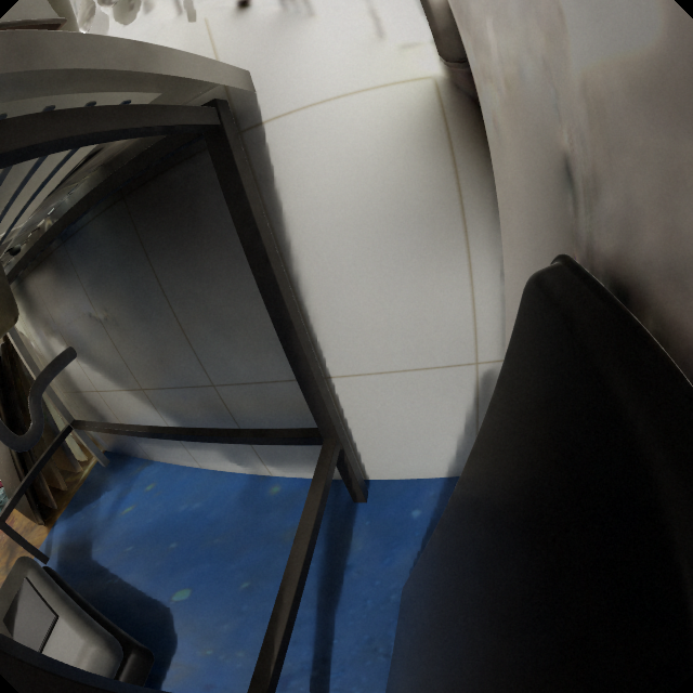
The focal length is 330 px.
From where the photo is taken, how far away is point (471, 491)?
19.6 cm

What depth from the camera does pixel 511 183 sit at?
24.6 centimetres

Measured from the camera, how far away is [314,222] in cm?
40.3

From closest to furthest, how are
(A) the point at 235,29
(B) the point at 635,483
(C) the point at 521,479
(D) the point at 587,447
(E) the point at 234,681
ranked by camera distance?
(B) the point at 635,483, (D) the point at 587,447, (C) the point at 521,479, (A) the point at 235,29, (E) the point at 234,681

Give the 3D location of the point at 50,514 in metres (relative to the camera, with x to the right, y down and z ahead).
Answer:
(-1.109, 0.630, 0.755)

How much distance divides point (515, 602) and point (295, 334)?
1.278 ft

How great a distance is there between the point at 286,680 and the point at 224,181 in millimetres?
773

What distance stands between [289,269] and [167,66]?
31.1 cm

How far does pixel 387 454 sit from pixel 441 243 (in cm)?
43.2

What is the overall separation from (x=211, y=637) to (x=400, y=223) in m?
0.808

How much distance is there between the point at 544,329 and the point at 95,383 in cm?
102.8

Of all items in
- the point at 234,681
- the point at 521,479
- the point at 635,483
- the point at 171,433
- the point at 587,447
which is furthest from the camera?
the point at 171,433

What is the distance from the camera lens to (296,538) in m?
0.394

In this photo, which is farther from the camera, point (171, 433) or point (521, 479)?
point (171, 433)

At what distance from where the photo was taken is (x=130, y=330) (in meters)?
0.590

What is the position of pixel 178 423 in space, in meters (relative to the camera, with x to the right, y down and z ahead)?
(-0.427, 0.197, 0.744)

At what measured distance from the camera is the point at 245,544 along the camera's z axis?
2.048 ft

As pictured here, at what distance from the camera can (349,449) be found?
586 mm

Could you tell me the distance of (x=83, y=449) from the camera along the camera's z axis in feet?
3.473

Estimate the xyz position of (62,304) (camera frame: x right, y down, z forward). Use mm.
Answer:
(-709, -104, 599)

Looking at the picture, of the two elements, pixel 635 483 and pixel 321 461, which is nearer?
pixel 635 483

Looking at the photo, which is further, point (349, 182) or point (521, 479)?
point (349, 182)

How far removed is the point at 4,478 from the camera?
0.729 meters
